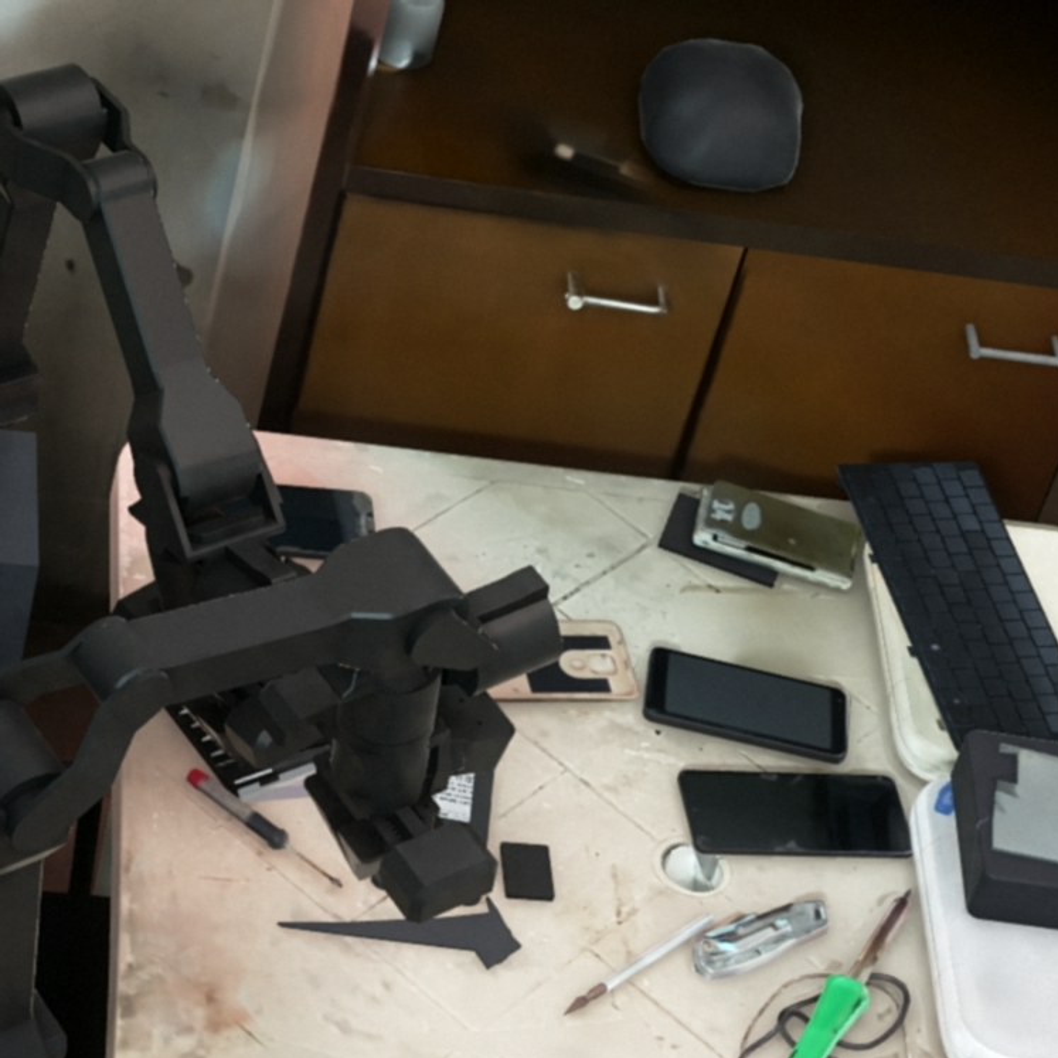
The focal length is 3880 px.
Operator: How long would a straight line from the black laptop keyboard located at x=990, y=676 to the silver folding knife located at x=727, y=942 be? Don't use digits.
Robot: one foot
Operator: How far from the camera would you say the black laptop keyboard located at x=990, y=676 is? Don't use digits.
Robot: nine feet
Operator: Could you estimate how far the black phone located at x=839, y=823 is from the camera? Don't use digits.
Robot: nine feet
Operator: How much distance separates the camera from the metallic rectangular slab located at x=738, y=551? Don't use digits.
Robot: ten feet
